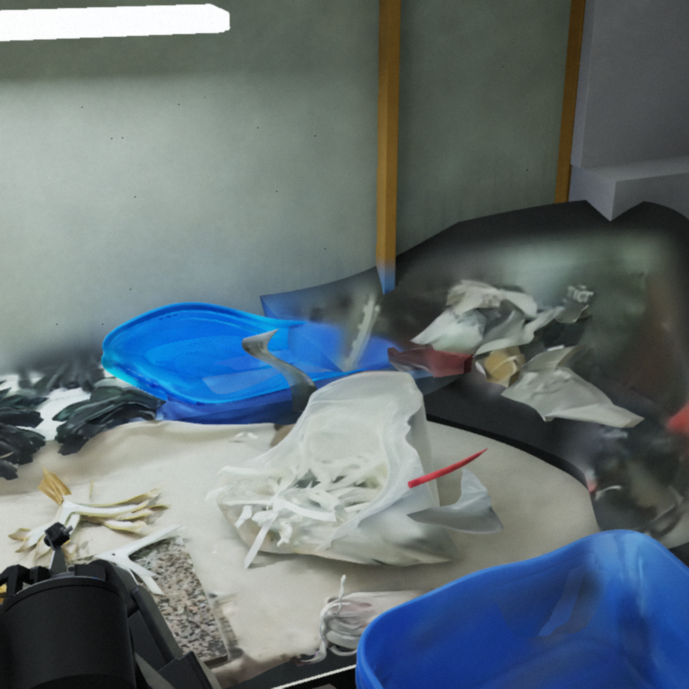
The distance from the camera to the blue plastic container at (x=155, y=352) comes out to 2.18 metres.
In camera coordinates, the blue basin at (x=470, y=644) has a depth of 1.57 metres.
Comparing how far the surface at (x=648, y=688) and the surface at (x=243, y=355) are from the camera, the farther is the surface at (x=243, y=355).
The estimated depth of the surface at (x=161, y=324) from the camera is 2.14 metres.
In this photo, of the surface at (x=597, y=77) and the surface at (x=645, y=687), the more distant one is the surface at (x=597, y=77).
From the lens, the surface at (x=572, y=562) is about 1.65 metres away.
